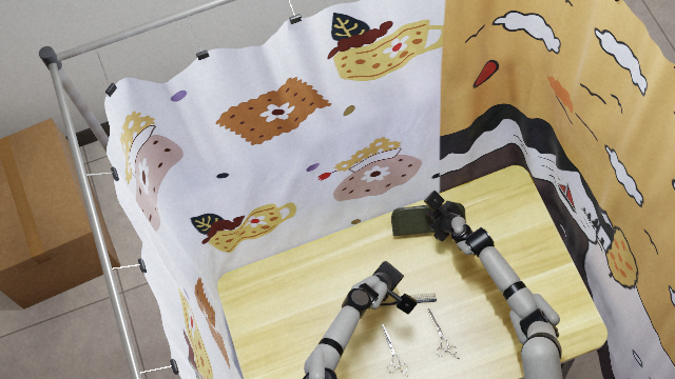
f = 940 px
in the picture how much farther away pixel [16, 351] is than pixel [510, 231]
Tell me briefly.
2.5 ft farther.
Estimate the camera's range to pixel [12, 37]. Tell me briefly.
10.5 ft.
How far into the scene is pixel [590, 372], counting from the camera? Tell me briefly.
It's 10.9 ft away.
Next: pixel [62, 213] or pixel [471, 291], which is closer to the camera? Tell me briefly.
pixel [471, 291]
